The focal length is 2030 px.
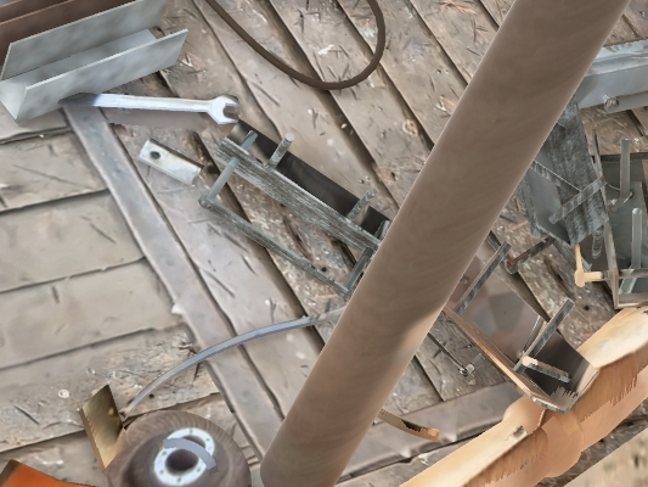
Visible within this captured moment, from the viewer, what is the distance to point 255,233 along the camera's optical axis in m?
1.729

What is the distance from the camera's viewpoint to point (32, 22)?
69.11 inches

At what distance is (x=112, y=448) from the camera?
1549 millimetres

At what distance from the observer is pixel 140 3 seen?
71.46 inches

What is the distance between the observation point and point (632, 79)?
2.003 metres

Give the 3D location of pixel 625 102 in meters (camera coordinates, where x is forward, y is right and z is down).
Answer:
(1.979, 0.294, -0.137)

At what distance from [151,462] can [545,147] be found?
19.98 inches

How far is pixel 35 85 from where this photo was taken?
5.614 feet

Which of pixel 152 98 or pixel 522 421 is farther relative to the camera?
pixel 152 98

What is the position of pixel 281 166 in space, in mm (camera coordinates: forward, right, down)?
(1786, -37, -68)

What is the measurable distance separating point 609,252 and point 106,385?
1.524 feet

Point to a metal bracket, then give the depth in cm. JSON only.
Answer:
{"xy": [260, 164], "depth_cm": 173.6}

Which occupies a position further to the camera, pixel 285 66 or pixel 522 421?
pixel 285 66

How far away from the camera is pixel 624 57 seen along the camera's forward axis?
1.997 meters

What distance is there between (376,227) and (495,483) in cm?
30.2

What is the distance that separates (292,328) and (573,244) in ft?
0.862

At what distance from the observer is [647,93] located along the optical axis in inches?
78.35

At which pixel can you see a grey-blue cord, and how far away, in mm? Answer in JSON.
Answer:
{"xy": [146, 393], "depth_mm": 1600}

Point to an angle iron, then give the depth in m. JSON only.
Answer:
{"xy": [60, 74], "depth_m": 1.786}

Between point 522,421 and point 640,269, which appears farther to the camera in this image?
point 640,269
